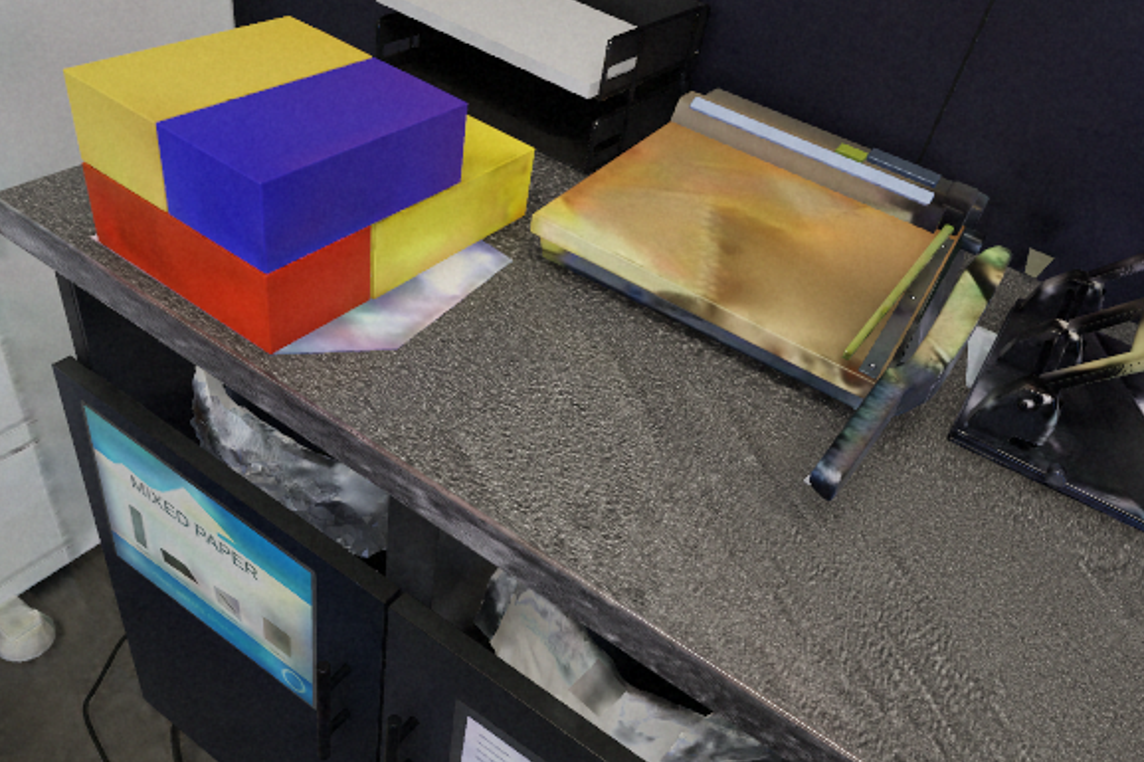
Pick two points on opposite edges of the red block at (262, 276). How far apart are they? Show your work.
True span ≈ 20.2 cm
Edges: (99, 240), (369, 300)
Span in pixels = sqrt((369 - 99)^2 + (300 - 240)^2) = 277 px
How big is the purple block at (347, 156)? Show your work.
True span ≈ 21.4 cm
Edges: (168, 210), (466, 121)
Span in pixels = sqrt((466 - 168)^2 + (210 - 121)^2) = 311 px
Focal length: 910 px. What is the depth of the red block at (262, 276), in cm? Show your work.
Depth = focal length * true span / span in pixels = 910 * 20.2 / 277 = 66.4 cm
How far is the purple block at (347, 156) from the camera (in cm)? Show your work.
Depth = focal length * true span / span in pixels = 910 * 21.4 / 311 = 62.6 cm
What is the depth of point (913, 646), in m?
0.539
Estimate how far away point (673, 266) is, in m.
0.702
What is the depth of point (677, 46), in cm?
92.7
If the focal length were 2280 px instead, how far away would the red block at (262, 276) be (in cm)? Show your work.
Depth = focal length * true span / span in pixels = 2280 * 20.2 / 277 = 166.3 cm
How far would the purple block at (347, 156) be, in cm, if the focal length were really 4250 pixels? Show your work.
Depth = focal length * true span / span in pixels = 4250 * 21.4 / 311 = 292.4 cm
